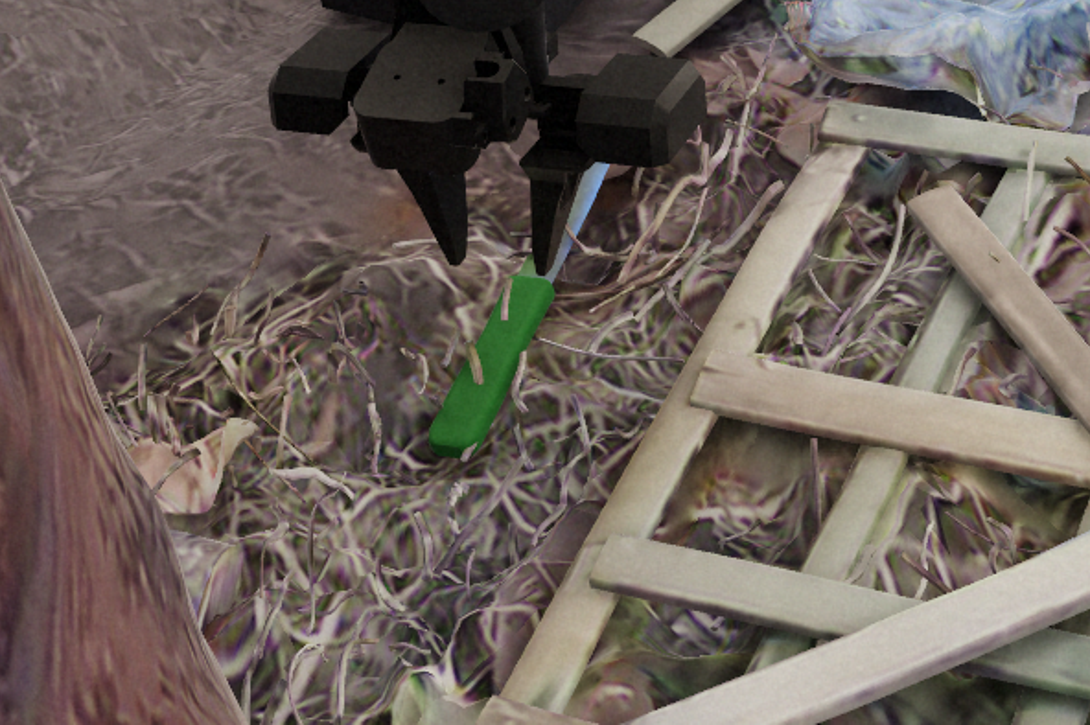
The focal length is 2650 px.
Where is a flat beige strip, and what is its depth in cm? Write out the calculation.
Location: (960, 223)
Opposite edges: (1027, 358), (1069, 323)
Size in the image = sqrt((1069 - 1027)^2 + (358 - 323)^2) = 55 px
True size: about 2.4 cm
Distance from the camera = focal length * true size / size in the image = 2650 * 2.4 / 55 = 115.6 cm
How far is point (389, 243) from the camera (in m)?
1.290
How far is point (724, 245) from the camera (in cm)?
123.2
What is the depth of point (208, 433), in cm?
119.4
